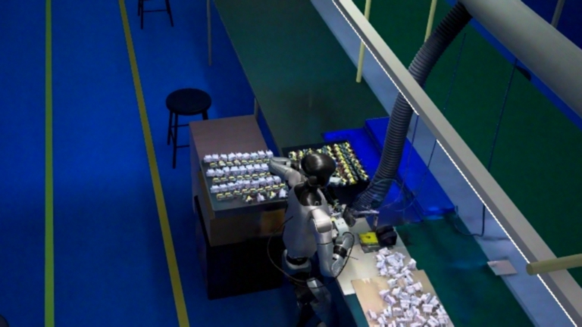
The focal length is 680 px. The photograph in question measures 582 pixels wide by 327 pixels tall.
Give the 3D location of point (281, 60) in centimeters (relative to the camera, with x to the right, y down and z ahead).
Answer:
(-6.1, -66.7, 441.6)

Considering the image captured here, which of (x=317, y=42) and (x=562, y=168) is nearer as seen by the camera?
(x=562, y=168)

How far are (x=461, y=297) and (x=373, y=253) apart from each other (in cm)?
42.7

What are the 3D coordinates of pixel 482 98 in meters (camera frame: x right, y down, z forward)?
(1.163, -0.394, 4.160)

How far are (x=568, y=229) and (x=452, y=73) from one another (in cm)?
146.5

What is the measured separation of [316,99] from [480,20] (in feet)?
5.48

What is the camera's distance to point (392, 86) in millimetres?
4223

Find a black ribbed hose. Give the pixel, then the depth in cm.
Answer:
(423, 56), 267.5 cm

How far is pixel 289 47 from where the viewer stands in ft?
14.96

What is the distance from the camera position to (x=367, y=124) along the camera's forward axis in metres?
3.83

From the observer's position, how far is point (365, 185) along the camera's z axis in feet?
11.29

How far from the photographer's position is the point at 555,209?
3371 millimetres

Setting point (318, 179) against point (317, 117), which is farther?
point (317, 117)

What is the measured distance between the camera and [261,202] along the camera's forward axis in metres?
3.43

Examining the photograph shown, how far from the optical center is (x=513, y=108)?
4089 mm

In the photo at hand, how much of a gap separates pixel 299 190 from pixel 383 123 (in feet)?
3.92

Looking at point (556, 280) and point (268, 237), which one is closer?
point (556, 280)

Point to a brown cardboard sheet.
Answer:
(369, 287)

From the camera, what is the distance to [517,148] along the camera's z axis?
148.16 inches
